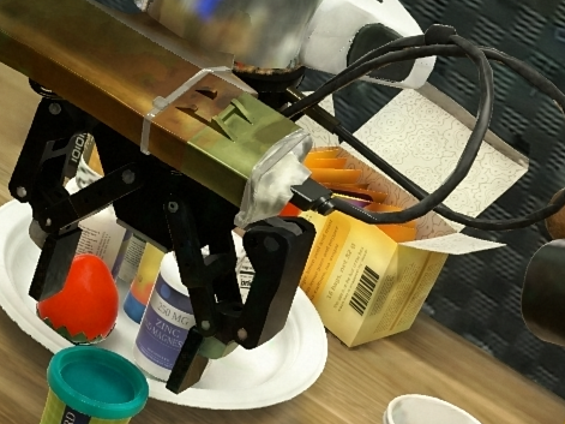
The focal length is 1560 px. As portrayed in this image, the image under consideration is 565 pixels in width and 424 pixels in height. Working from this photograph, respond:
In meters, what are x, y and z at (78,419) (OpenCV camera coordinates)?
(-0.098, 0.099, 0.745)

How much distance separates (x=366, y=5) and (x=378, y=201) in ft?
1.250

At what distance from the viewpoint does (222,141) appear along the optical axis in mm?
585

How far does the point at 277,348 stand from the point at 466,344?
0.162 metres

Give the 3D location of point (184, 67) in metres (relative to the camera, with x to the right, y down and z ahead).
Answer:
(-0.038, -0.056, 0.607)

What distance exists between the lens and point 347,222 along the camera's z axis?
38.20 inches

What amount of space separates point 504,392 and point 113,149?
396mm

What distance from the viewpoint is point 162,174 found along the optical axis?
69.9 centimetres

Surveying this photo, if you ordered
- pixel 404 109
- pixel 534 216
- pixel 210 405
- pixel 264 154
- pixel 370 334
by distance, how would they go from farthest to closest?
pixel 404 109, pixel 370 334, pixel 210 405, pixel 534 216, pixel 264 154

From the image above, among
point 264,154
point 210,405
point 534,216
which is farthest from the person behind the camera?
point 210,405

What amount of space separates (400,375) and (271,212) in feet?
1.367

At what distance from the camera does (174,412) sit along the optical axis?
33.64 inches

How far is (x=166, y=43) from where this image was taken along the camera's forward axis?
2.050 ft

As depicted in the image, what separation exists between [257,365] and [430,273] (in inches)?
5.62

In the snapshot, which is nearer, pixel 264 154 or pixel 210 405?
pixel 264 154

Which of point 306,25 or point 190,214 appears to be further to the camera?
point 190,214

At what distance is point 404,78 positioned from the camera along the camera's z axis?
26.56 inches

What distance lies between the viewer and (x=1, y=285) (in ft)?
2.820

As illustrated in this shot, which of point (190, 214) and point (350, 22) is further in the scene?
point (190, 214)

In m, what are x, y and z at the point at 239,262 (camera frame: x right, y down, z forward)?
(-0.023, 0.027, 0.850)

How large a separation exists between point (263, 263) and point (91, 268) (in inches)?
7.92

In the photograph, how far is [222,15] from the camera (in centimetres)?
63.0

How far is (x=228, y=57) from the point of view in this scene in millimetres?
635
